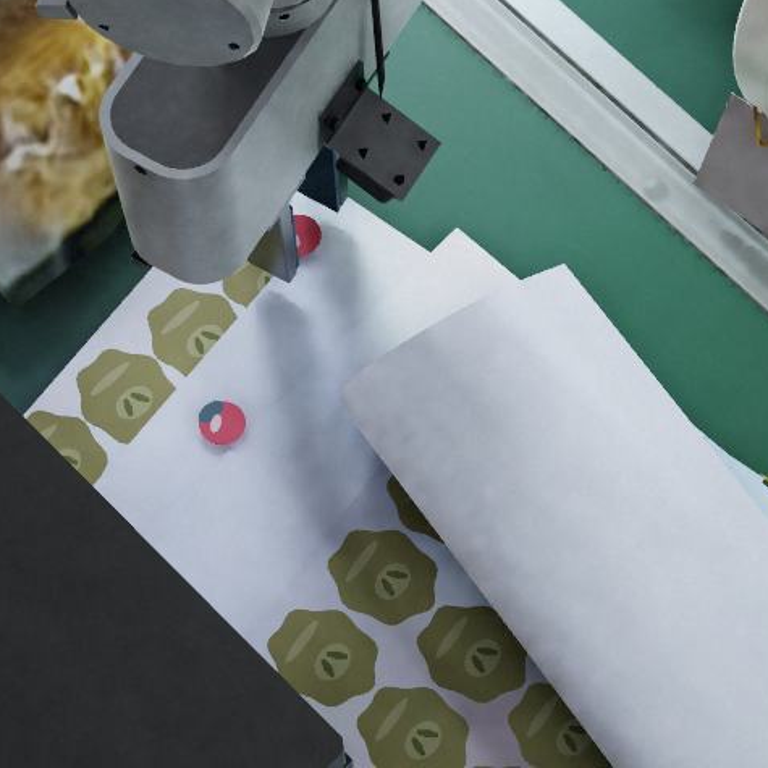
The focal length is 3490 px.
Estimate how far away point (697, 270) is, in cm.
135.1
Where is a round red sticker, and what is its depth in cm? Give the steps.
Pixel: (223, 421)
Opposite edges: (198, 422), (245, 422)
Size in the image = 245 - 198 = 47 px
Physical size ≈ 1.8 cm
Distance from the camera = focal length × physical size / size in the image = 3490 × 1.8 / 47 = 133.7 cm
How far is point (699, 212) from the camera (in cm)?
135.8
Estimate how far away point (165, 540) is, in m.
1.31
